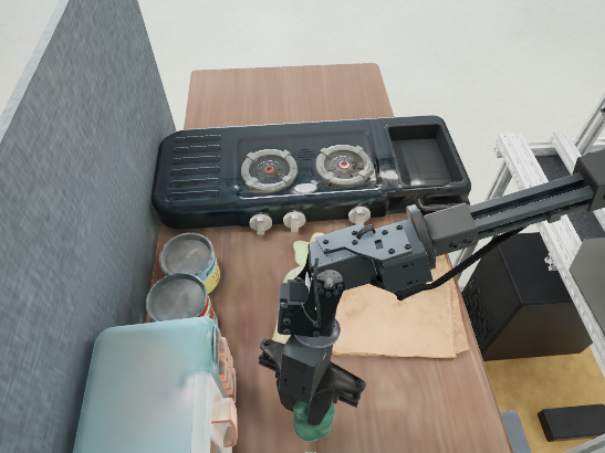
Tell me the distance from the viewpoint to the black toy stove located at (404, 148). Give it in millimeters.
743

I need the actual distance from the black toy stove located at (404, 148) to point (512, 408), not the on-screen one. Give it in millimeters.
664

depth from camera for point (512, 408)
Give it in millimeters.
1009

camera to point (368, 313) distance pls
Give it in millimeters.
577

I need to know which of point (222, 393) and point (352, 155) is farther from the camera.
point (352, 155)

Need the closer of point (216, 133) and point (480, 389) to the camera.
point (480, 389)

